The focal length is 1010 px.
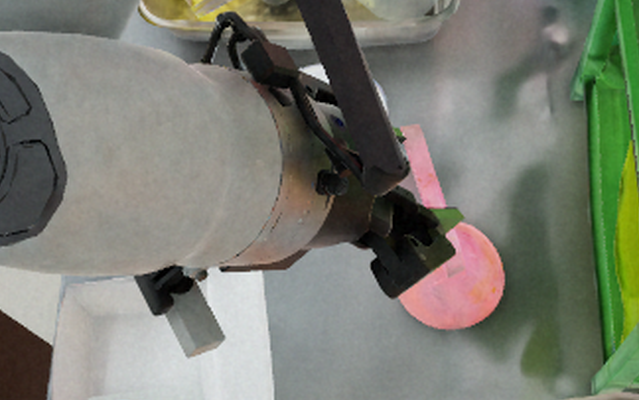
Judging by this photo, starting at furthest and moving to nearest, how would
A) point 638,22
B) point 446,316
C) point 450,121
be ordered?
point 450,121, point 446,316, point 638,22

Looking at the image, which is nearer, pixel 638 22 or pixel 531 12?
pixel 638 22

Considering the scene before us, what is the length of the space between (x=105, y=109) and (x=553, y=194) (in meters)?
0.639

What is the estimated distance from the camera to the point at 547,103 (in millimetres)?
937

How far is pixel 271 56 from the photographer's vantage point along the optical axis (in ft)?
1.406

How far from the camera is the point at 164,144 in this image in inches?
13.74

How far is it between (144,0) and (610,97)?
0.429m

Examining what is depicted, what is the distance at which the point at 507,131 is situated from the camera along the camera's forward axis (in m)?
0.930

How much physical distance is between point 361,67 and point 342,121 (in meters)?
0.094

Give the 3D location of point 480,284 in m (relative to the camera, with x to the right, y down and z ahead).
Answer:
(0.134, 0.071, 0.850)

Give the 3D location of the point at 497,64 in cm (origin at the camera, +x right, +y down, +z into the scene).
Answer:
(16.6, -12.6, 95.3)

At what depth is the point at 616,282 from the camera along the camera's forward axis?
2.826 ft

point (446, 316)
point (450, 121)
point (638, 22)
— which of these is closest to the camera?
point (638, 22)

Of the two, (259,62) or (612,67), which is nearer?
(259,62)

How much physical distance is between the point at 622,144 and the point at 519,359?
21.0 cm

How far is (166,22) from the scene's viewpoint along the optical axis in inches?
35.90

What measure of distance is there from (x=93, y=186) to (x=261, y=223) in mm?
102

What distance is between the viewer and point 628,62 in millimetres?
718

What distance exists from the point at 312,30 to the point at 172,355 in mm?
528

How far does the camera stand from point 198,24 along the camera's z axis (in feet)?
2.975

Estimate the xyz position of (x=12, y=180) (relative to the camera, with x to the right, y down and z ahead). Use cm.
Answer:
(-9.7, -0.6, 31.9)

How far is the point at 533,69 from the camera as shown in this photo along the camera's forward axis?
37.36 inches

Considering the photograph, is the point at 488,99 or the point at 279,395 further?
the point at 488,99
